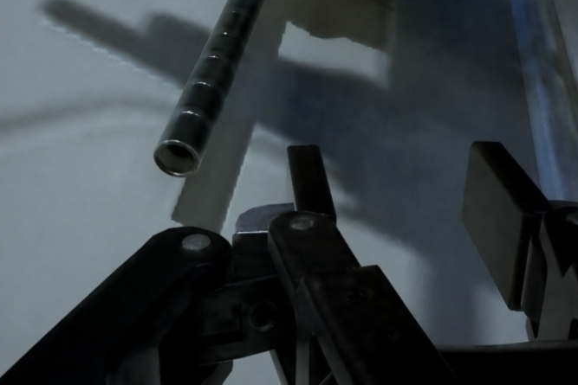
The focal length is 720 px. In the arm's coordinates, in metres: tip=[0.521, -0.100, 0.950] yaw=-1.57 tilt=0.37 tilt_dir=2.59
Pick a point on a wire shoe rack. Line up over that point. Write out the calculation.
Wire shoe rack: pixel (173, 143)
Going straight down, the gripper lands: above the image
Gap right in the image ≈ -0.093 m
Gap up in the image ≈ -0.088 m
Image right, in the arm's axes = (cos(yaw), sin(yaw)) = (cos(-1.57), sin(-1.57)) = (0.001, -1.000)
Image up, in the arm's axes = (-sin(yaw), cos(yaw)) = (1.000, 0.001)
Move = gap right · image right + gap up · image up = -0.093 · (0.001, -1.000) + (-0.088) · (1.000, 0.001) = (-0.088, 0.093) m
Target = tip + move = (0.521, -0.100) + (-0.088, 0.093) = (0.433, -0.007) m
Distance to move = √((-0.088)² + 0.093²) = 0.128 m
Already lined up (within 0.02 m)? 0.128 ≥ 0.02, so no
